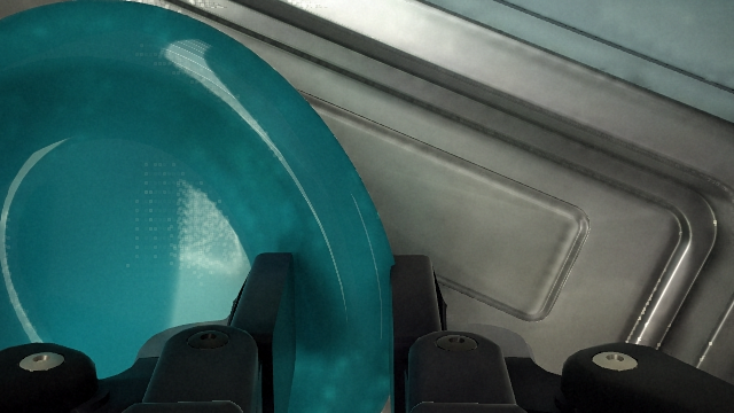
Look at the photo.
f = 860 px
Question: Estimate the distance between the camera and the point at column 96, row 399.
Answer: 100 mm

Question: Work out how far the point at column 607, row 51 is from the camera's viewpoint.
Answer: 153 mm

Question: Could you estimate how far the point at column 20, row 142 is from the camera?
Answer: 158 mm

Question: At what distance from the camera does the point at column 543, row 83 appear?
Answer: 153 mm

